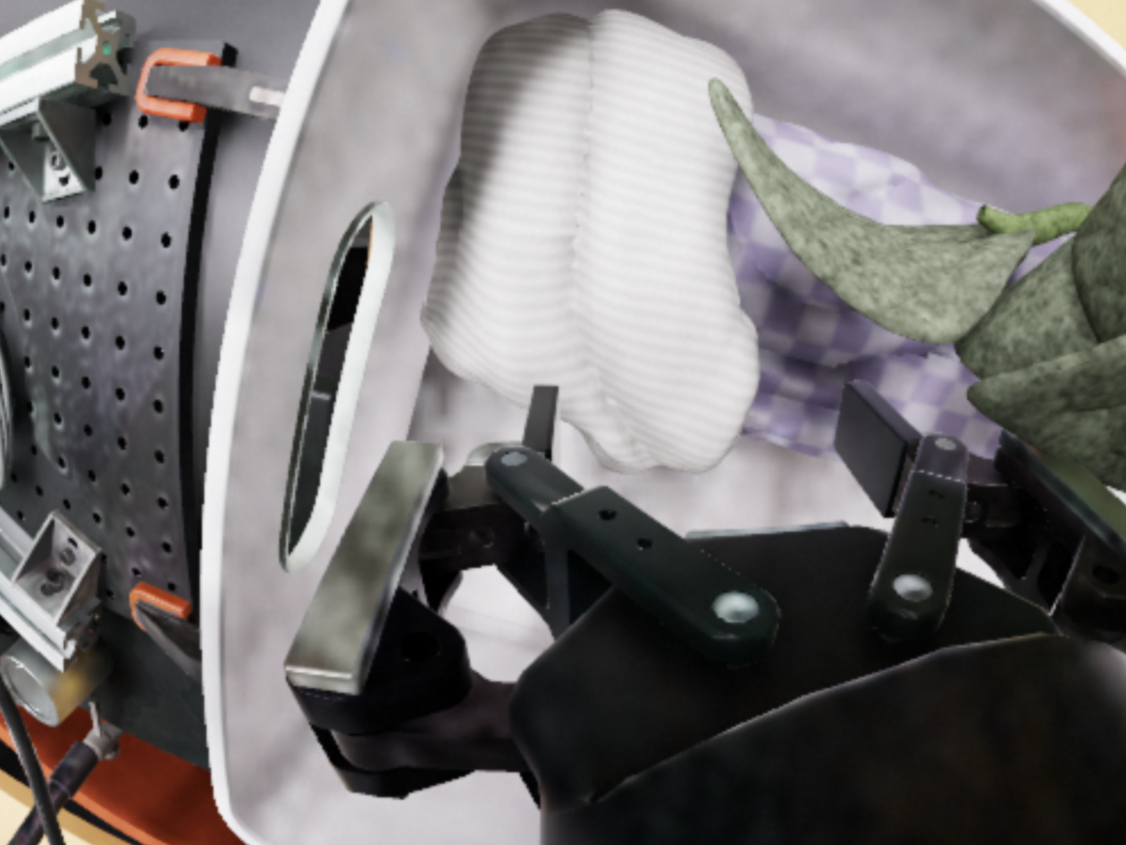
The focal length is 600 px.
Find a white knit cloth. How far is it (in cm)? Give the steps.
Location: (602, 130)
Endpoints: (435, 241), (728, 241)
Span in pixels = 728 - 435 = 293 px
Actual span ≈ 8.7 cm
Distance = focal length · actual span / span in pixels = 600 · 8.7 / 293 = 17.8 cm
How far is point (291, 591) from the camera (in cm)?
14.6
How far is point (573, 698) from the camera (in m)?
0.064
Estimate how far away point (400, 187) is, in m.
0.148
